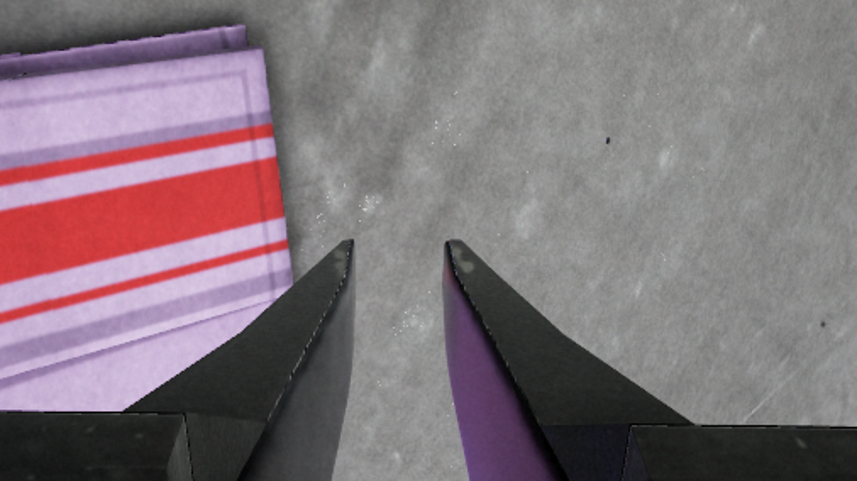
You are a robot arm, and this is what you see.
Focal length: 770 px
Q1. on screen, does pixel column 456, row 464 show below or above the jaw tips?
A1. Pixel column 456, row 464 appears below the jaw tips in the image.

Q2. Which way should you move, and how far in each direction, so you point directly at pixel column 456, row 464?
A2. Aiming the tool tip at pixel column 456, row 464 without moving forward requires 25 millimetres to the right and 177 millimetres down.

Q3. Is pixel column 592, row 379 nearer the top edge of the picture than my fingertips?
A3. No.

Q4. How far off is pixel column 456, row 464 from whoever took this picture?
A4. Pixel column 456, row 464 is at a depth of 320 millimetres.

